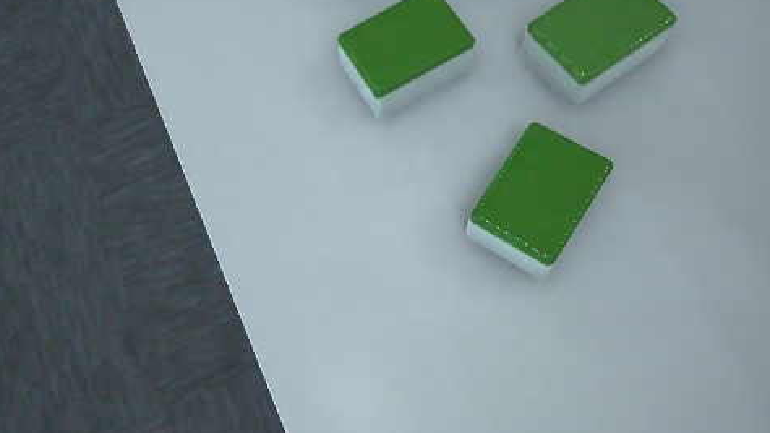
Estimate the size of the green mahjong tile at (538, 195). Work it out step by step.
Real size ≈ 5.6 cm
Opposite edges: (501, 256), (572, 141)
Size in pixels = sqrt((572 - 501)^2 + (256 - 141)^2) = 135 px
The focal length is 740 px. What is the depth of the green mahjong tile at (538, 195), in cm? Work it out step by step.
Depth = focal length * real size / size in pixels = 740 * 5.6 / 135 = 30.7 cm
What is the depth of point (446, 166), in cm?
34.1
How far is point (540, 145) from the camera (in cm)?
30.9
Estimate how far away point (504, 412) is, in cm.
29.9
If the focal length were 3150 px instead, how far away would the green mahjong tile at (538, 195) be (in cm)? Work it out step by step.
Depth = focal length * real size / size in pixels = 3150 * 5.6 / 135 = 130.7 cm
